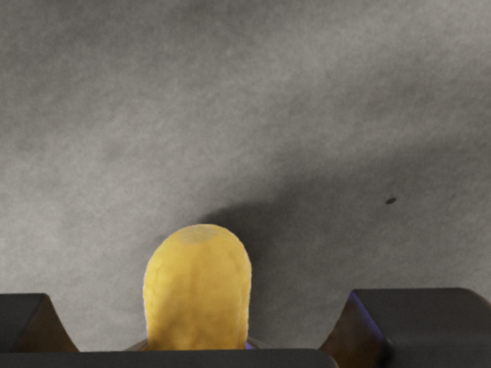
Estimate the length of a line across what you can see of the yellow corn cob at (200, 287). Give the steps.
Real span ≈ 3.9 cm
Edges: (143, 287), (251, 287)
Span in the image = 251 - 143 = 108 px
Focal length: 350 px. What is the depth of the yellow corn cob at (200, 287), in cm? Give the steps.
Distance from the camera = focal length · real span / span in the image = 350 · 3.9 / 108 = 12.6 cm
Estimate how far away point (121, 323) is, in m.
0.18
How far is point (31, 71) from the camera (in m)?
0.15
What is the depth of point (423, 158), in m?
0.16
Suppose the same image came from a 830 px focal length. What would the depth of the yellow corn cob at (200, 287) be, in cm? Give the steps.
Distance from the camera = focal length · real span / span in the image = 830 · 3.9 / 108 = 30.0 cm
